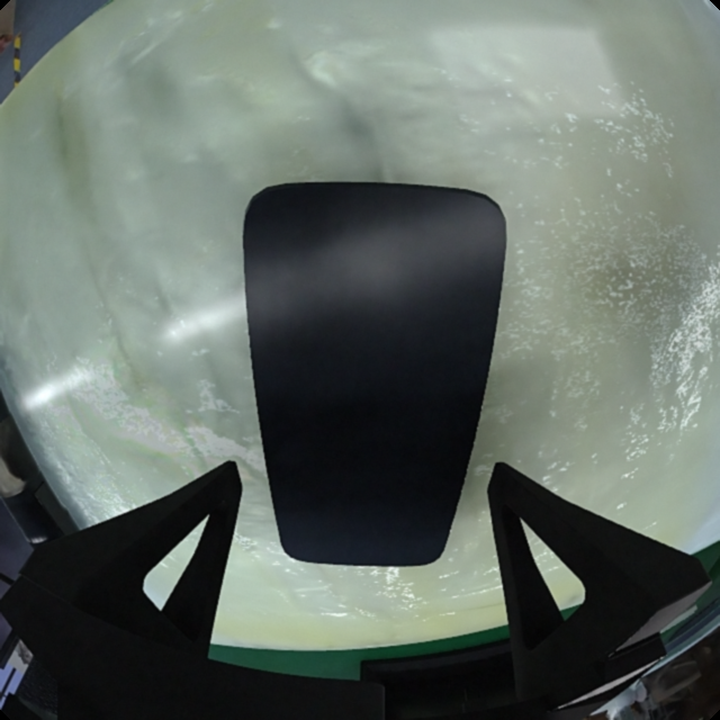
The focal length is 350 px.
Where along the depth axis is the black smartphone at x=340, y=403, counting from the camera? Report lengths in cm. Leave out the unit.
10.8
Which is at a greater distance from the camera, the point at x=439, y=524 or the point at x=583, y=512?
point at x=439, y=524
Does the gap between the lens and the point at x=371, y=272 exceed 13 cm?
no
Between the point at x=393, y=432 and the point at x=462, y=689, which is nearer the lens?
point at x=393, y=432
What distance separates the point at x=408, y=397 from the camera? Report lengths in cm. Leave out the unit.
10.7
